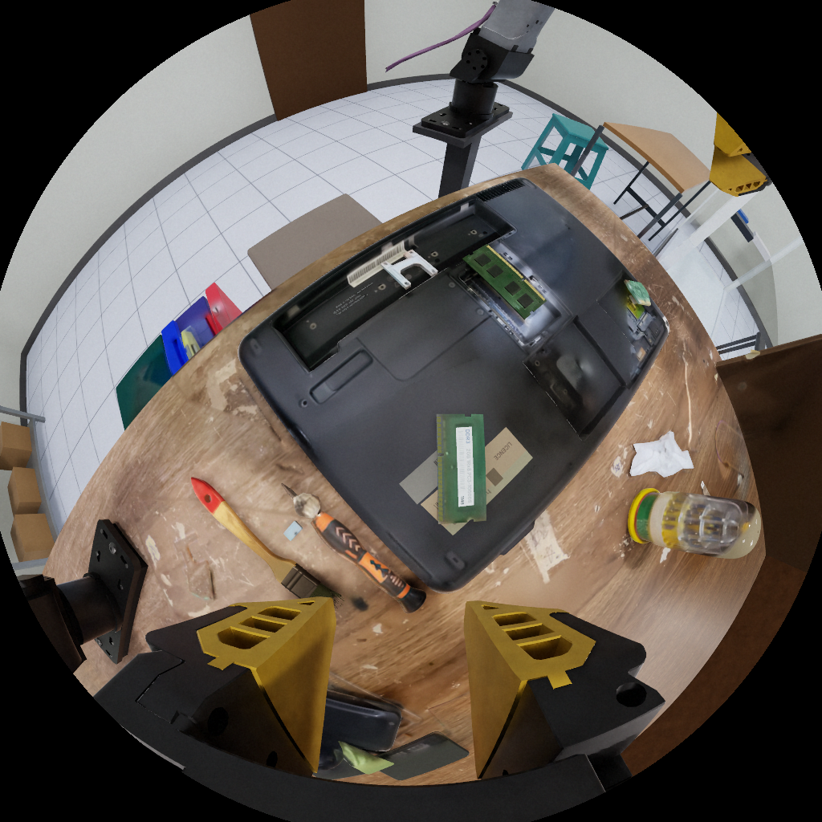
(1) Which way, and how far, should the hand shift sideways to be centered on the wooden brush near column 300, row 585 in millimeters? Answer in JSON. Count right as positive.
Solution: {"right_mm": -77}
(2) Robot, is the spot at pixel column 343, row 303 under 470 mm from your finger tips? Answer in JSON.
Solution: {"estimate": true}
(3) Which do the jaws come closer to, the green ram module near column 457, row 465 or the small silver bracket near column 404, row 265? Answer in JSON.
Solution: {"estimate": "green ram module"}
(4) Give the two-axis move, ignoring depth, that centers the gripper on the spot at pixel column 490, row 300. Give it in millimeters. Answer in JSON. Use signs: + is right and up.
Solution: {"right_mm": 66, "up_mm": 161}
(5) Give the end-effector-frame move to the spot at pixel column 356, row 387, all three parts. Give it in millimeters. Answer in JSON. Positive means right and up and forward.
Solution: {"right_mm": -31, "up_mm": 91, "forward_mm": 95}
